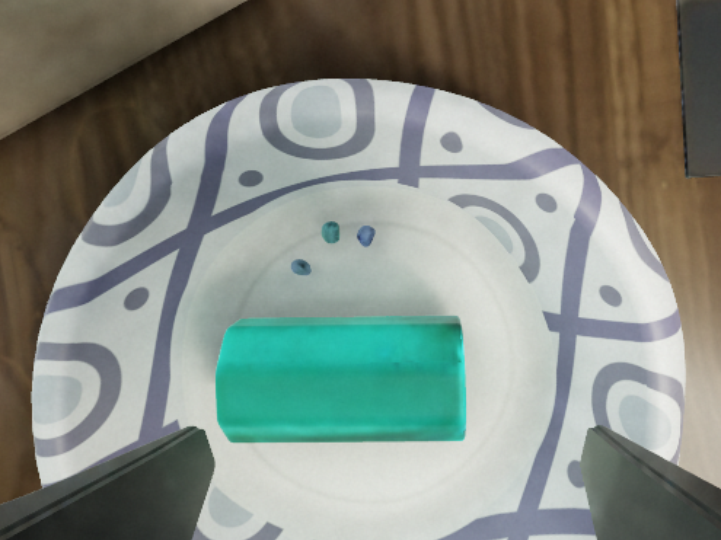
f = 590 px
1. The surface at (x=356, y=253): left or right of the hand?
left
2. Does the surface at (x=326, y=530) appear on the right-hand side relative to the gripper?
nope
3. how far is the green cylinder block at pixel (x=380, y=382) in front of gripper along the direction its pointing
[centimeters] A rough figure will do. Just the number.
3
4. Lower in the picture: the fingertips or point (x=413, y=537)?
point (x=413, y=537)
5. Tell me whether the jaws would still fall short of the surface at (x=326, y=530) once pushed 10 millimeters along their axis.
yep
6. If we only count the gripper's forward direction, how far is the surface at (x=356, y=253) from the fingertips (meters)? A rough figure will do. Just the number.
0.07
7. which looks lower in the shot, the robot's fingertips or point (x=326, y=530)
point (x=326, y=530)
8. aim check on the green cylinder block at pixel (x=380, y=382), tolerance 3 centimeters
yep
